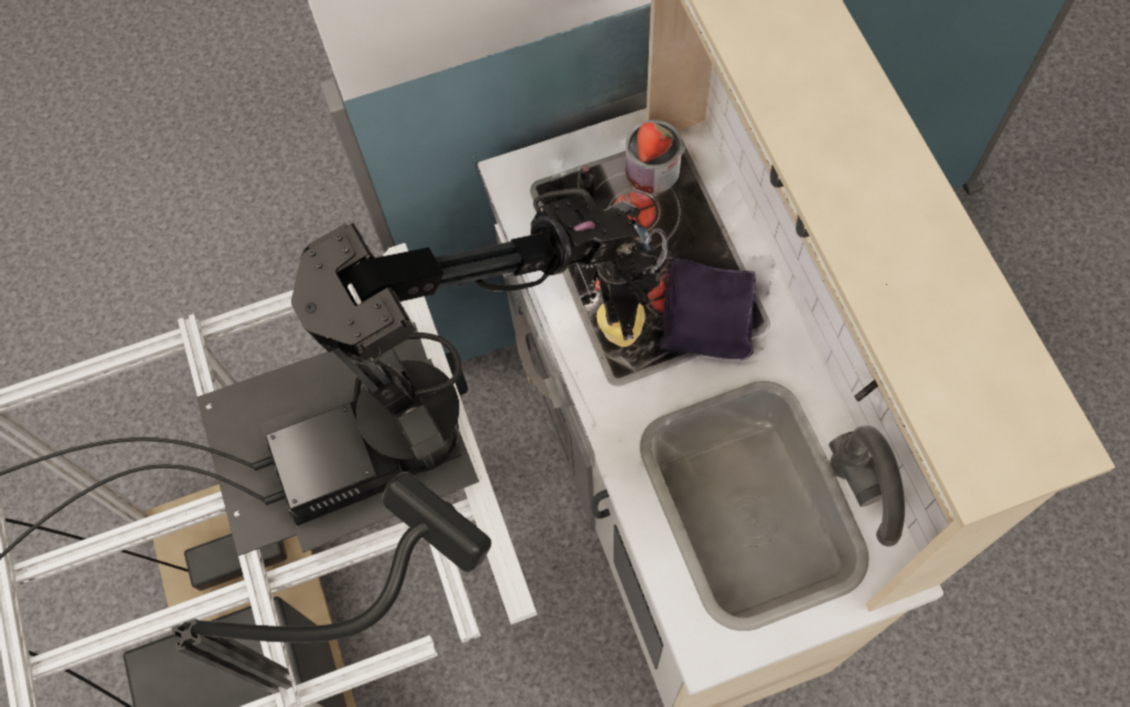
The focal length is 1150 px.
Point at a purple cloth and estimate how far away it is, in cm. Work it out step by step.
Pixel: (720, 306)
Edges: (664, 302), (752, 316)
Span in pixels = sqrt((752 - 664)^2 + (316 - 302)^2) = 89 px
Physical span: about 9.8 cm
Depth = focal length * physical span / span in pixels = 1150 * 9.8 / 89 = 126.6 cm
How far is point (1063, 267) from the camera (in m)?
1.986
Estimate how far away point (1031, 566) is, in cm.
179.0
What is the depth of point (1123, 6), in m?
2.195
